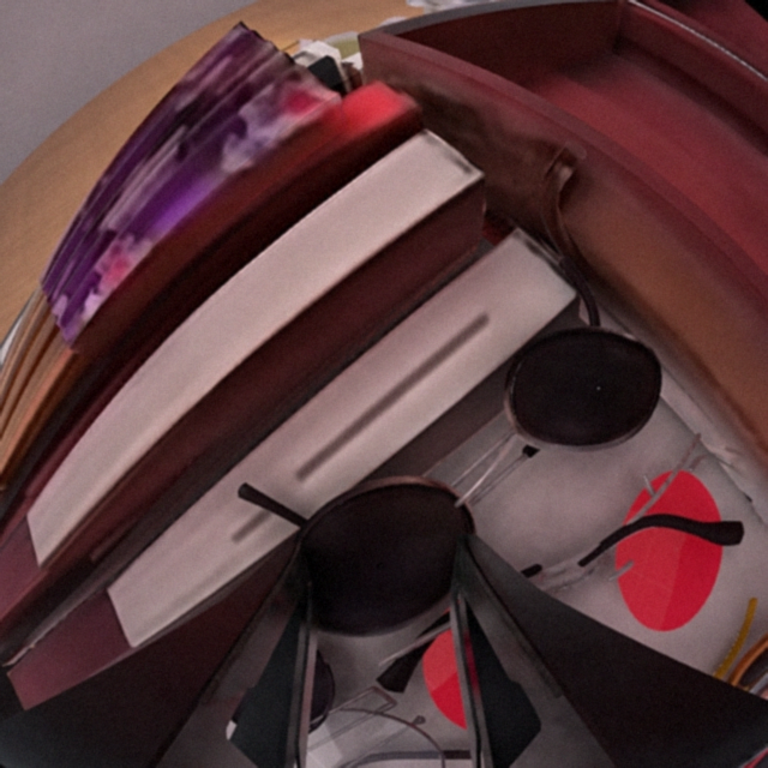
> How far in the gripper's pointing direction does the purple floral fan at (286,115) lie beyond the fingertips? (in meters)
0.031 meters
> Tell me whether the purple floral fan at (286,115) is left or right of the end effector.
left
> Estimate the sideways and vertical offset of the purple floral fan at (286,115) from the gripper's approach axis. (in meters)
left: 0.023 meters, up: 0.107 meters
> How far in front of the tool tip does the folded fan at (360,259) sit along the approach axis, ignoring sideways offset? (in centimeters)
2.1 centimeters
